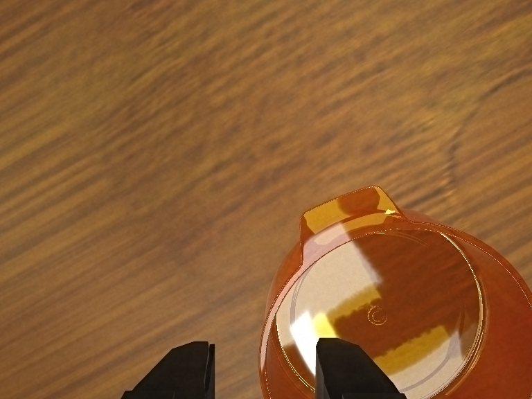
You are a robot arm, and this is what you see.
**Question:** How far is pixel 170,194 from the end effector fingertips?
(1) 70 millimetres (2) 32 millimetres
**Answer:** (1) 70 millimetres

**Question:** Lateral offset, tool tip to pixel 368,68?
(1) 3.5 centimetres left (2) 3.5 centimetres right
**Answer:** (2) 3.5 centimetres right

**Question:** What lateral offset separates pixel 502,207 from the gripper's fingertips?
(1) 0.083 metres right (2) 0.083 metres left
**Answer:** (1) 0.083 metres right

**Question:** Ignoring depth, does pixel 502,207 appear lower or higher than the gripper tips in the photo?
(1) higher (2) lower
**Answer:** (1) higher

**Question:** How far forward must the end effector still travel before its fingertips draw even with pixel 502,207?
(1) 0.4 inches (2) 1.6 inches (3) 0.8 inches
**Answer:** (2) 1.6 inches

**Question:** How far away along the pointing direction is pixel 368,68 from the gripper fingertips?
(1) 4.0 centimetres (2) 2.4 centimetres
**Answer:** (1) 4.0 centimetres

